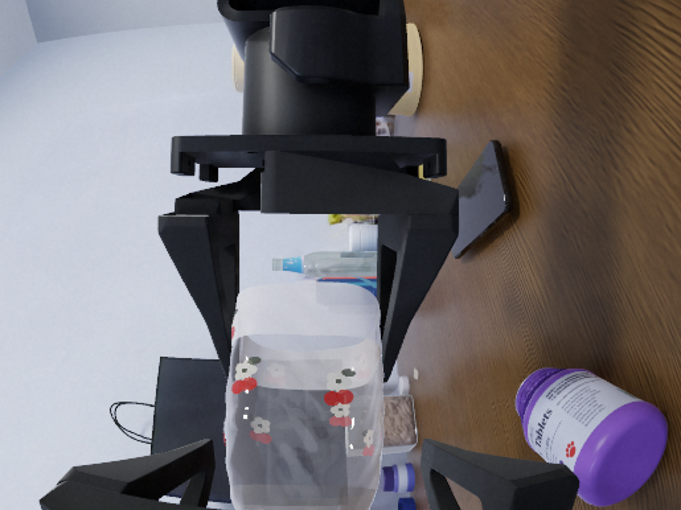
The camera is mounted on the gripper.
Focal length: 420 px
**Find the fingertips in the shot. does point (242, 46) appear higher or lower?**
higher

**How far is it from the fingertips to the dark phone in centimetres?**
30.1 centimetres

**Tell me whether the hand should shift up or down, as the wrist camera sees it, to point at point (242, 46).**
up

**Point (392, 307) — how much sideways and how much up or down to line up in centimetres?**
right by 2.9 centimetres and up by 6.1 centimetres

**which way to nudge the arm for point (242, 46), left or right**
left

